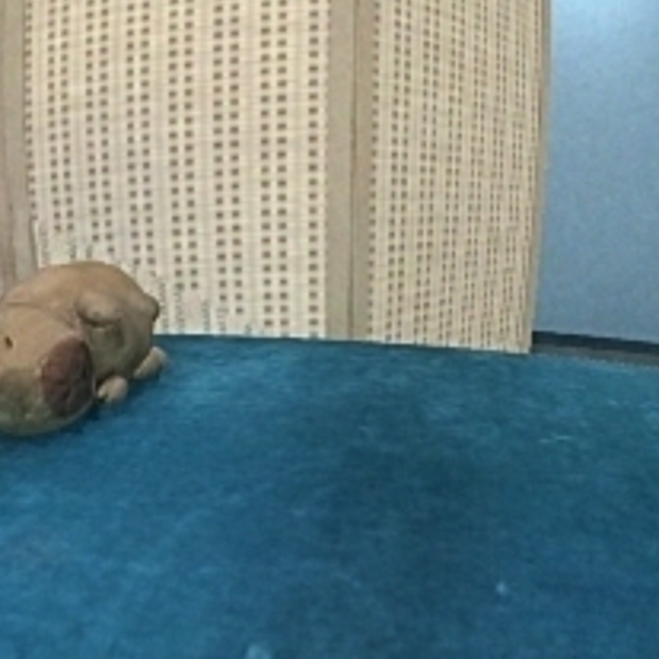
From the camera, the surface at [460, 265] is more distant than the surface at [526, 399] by 18 in.
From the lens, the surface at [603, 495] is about 14 in away.
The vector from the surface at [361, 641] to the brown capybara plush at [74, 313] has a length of 14 in.
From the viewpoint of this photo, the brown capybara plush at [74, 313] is 18 in away.
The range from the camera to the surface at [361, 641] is 9 in.
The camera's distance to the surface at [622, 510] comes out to 13 in.
